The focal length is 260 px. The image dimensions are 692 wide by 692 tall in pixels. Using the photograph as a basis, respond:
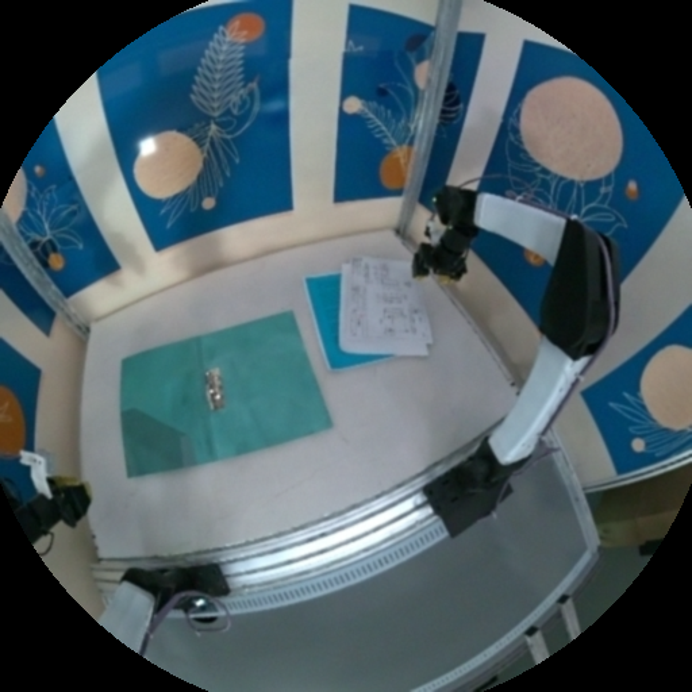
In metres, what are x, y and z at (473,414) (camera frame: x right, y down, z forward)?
(0.288, 0.154, 0.514)

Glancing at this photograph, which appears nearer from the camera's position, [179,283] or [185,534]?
[185,534]

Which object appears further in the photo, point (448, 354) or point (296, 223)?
point (296, 223)

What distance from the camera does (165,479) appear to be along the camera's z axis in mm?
387

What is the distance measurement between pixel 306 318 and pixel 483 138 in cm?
64.9

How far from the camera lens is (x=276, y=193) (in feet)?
1.954

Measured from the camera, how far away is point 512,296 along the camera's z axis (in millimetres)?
551

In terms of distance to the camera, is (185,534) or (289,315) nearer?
(185,534)

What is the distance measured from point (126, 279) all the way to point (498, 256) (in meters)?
1.050

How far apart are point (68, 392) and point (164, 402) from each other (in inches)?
16.08

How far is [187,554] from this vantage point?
320mm

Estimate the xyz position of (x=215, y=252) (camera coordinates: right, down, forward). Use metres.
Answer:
(-0.387, -0.278, 0.657)

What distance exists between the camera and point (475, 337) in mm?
628

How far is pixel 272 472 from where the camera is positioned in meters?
0.429

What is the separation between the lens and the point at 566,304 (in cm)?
17.7

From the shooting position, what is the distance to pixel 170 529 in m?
0.333

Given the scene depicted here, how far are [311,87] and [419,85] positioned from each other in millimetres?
308
